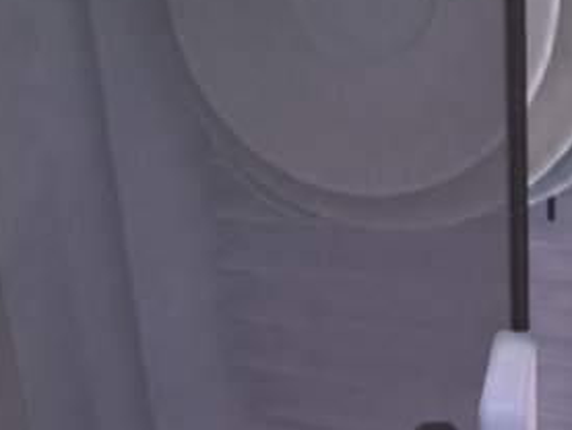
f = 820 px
(1) how far between the point at <564, 21> and the point at <558, 428>
Give it in meters. Reply in plain English.
Solution: The actual distance between the point at <564, 21> and the point at <558, 428> is close to 0.178m.
(2) camera to the point at <550, 315> distance pls
Give it in meters. Reply in plain English.
Solution: The range from the camera to the point at <550, 315> is 0.325m.
(3) If I'm looking through this camera, how far away is the point at <558, 428> in meters? Reply in plain English.
Solution: The z-distance from the camera to the point at <558, 428> is 0.340m.
(4) Determine whether the point at <546, 348> or the point at <564, 21> is closer to the camera. Reply in plain English.
Solution: Of the point at <546, 348> and the point at <564, 21>, nearest the camera position is the point at <564, 21>.
(5) From the camera's point of view, which is nearer: the point at <570, 362> or the point at <556, 71>? Reply in plain English.
Solution: Comparing the point at <570, 362> with the point at <556, 71>, the nearer to the camera is the point at <556, 71>.
(6) Distance, the point at <570, 362> to the point at <531, 242> in meters? Reply in plain English.
Solution: The real-world distance between the point at <570, 362> and the point at <531, 242> is approximately 0.052m.
